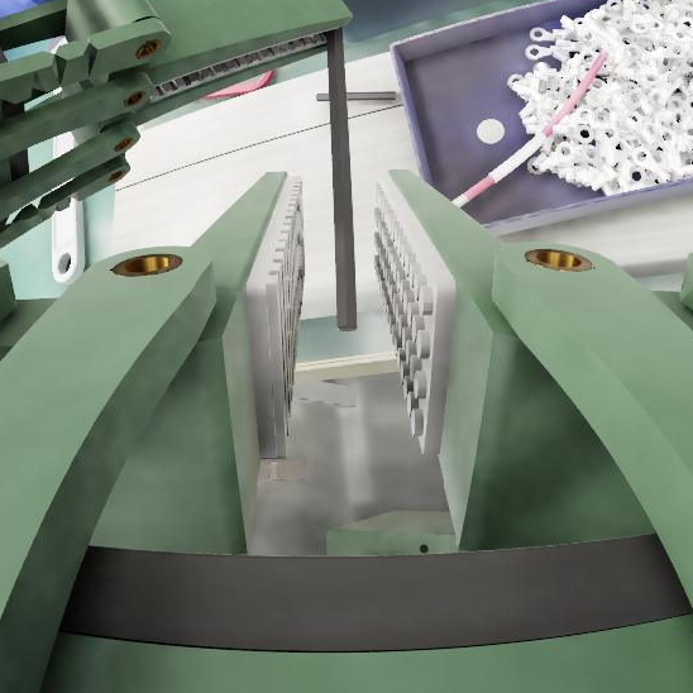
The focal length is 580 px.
> Lateral offset direction of the spot at pixel (540, 180) relative to the TCP: left or right?
right
> How far forward along the approach axis does the spot at pixel (61, 200) sit relative to the gripper's fingertips? [inches]
about 1.4 in
> Let me know the depth of the dark grey hex key @ (347, 238). [inches]
about 5.9 in
> What left-right shift would put the TCP in line with the spot at pixel (61, 200)? [inches]
3.1 in left
